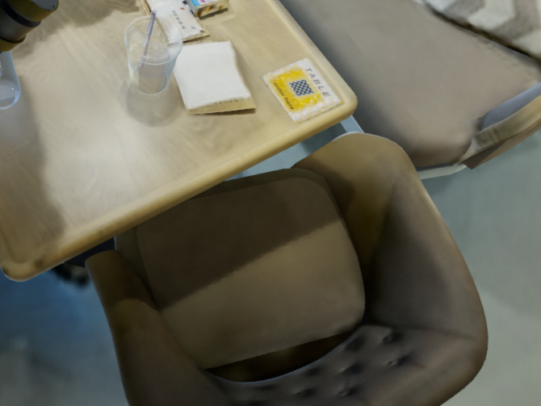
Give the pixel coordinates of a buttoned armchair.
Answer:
(384, 320)

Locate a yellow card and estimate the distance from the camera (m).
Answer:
(303, 84), 1.041 m

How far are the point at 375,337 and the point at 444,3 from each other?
33.12 inches

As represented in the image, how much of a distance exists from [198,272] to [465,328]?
0.452 meters

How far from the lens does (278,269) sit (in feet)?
3.757

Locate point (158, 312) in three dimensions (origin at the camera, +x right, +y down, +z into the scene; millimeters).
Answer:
(-199, 193, 1046)

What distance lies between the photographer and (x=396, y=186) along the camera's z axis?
1150 millimetres

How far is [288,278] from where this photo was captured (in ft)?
3.760

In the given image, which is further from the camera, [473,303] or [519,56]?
[519,56]

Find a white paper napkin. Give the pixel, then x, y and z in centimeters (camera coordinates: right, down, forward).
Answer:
[210,88], at (-10.3, -19.5, 98.6)

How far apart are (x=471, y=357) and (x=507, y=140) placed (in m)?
0.537

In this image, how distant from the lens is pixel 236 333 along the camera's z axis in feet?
3.519

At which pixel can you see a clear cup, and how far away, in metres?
[163, 43], 0.871 metres

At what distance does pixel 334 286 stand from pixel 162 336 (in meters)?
0.355

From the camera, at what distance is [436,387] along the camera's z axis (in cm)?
89.9

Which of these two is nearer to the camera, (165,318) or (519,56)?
(165,318)

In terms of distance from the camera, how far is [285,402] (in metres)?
0.970

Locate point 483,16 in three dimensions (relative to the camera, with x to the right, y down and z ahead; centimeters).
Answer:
(49.4, -44.0, 142.4)

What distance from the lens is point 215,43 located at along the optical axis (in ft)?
3.373

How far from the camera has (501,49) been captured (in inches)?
57.43
